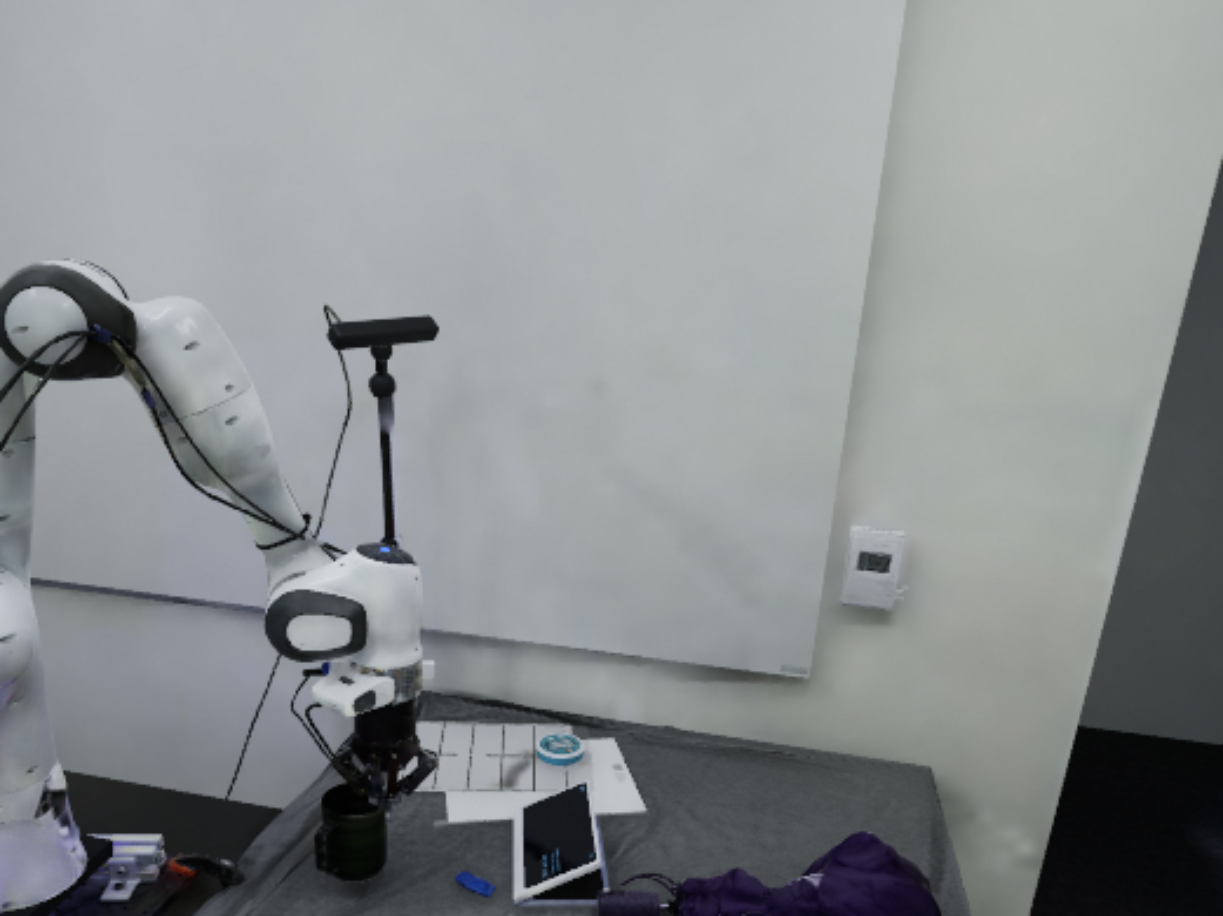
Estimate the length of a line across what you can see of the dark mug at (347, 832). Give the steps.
Actual size ~ 8.9 cm
Edge pixels: (316, 832), (386, 832)
Size in the image = 386 - 316 = 70 px
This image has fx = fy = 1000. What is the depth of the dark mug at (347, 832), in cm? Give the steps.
Depth = focal length * actual size / size in the image = 1000 * 8.9 / 70 = 127.1 cm
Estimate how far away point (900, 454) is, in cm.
147.5
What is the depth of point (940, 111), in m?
1.32
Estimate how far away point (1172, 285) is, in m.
1.32
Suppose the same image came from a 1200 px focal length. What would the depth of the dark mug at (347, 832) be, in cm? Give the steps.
Depth = focal length * actual size / size in the image = 1200 * 8.9 / 70 = 152.6 cm
